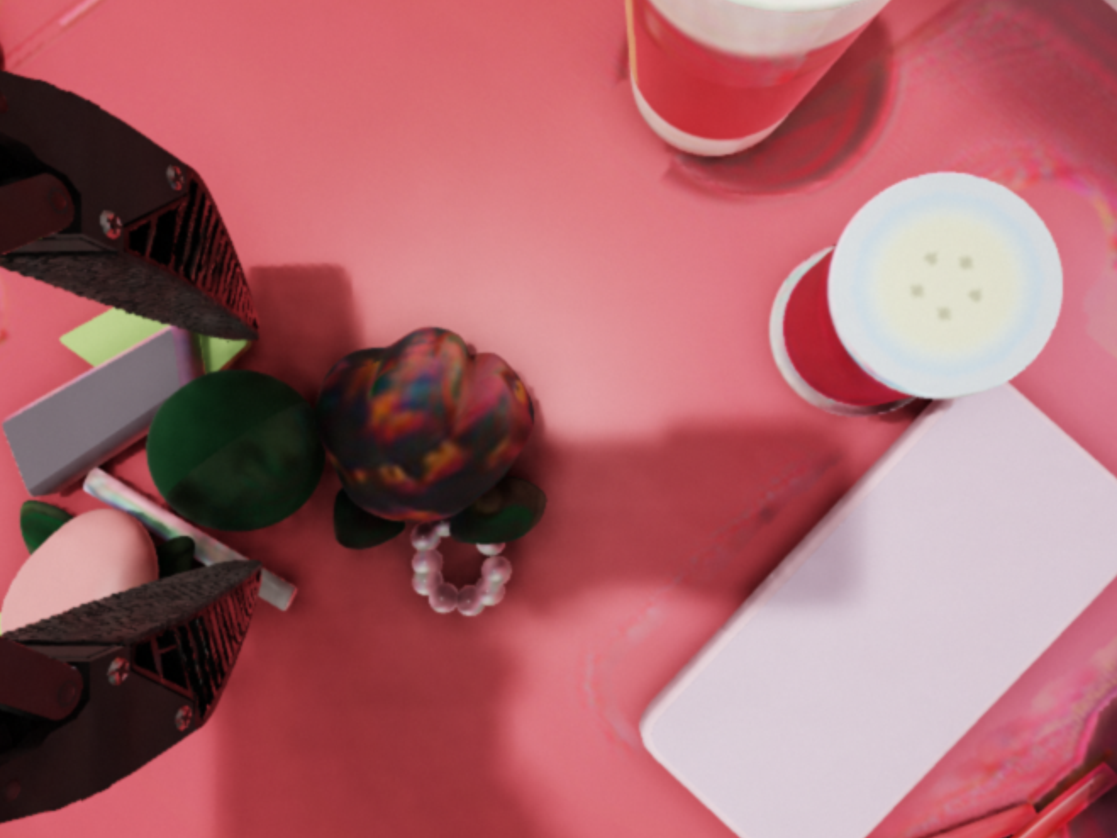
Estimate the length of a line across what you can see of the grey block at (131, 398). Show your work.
True size ≈ 6.3 cm
Edges: (17, 463), (203, 358)
Size in pixels = √((203 - 17)² + (463 - 358)²) = 214 px
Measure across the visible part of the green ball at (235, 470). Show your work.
True size ≈ 4.3 cm
Edges: (235, 369), (235, 530)
Size in pixels = 530 - 369 = 161 px
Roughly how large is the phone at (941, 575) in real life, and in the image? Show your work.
True size ≈ 14.6 cm
Edges: (717, 816), (1070, 438)
Size in pixels = √((1070 - 717)² + (816 - 438)²) = 517 px
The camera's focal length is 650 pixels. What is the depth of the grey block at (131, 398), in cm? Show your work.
Distance = focal length · true size / size in pixels = 650 · 6.3 / 214 = 19.1 cm
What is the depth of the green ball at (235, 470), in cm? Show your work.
Distance = focal length · true size / size in pixels = 650 · 4.3 / 161 = 17.4 cm
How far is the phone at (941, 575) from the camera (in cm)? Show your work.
Distance = focal length · true size / size in pixels = 650 · 14.6 / 517 = 18.4 cm
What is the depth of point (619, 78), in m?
0.198
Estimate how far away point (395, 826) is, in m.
0.201
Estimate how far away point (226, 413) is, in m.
0.161
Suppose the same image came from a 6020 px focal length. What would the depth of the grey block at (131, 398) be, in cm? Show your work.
Distance = focal length · true size / size in pixels = 6020 · 6.3 / 214 = 177.2 cm
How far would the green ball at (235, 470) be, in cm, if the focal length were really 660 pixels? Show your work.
Distance = focal length · true size / size in pixels = 660 · 4.3 / 161 = 17.6 cm
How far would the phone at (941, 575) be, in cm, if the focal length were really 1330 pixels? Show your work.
Distance = focal length · true size / size in pixels = 1330 · 14.6 / 517 = 37.6 cm
